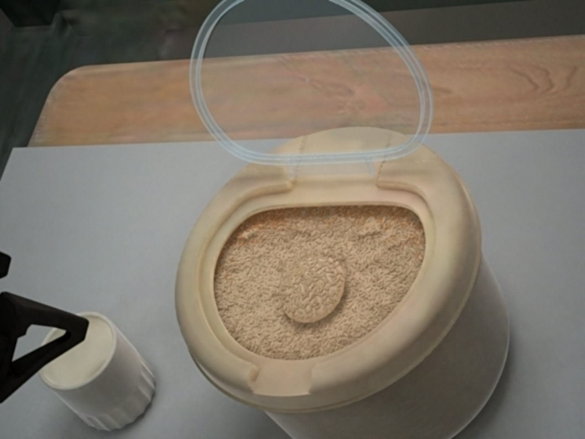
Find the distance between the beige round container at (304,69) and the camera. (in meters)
Close to 1.192 metres.
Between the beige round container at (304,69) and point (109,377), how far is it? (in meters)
It's about 0.282 metres.
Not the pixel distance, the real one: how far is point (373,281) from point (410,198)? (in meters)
The distance is about 0.058 metres.
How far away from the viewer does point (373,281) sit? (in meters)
Roughly 1.185 metres.
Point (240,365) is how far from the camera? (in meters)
It's roughly 1.168 metres from the lens.
